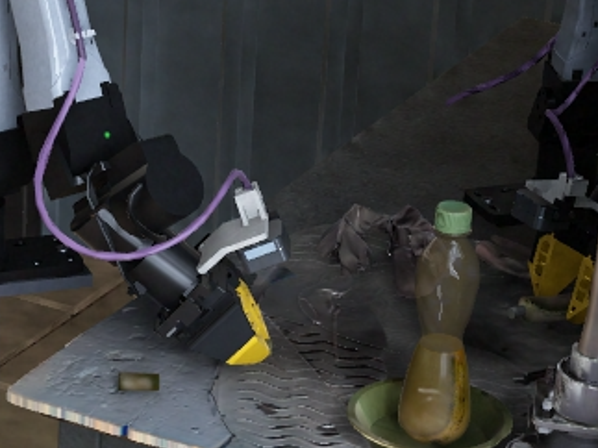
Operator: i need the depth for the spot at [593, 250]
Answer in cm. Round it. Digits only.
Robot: 217
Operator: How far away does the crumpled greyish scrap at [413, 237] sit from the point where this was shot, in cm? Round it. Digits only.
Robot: 230
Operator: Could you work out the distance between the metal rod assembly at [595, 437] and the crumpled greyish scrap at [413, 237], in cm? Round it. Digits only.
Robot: 45
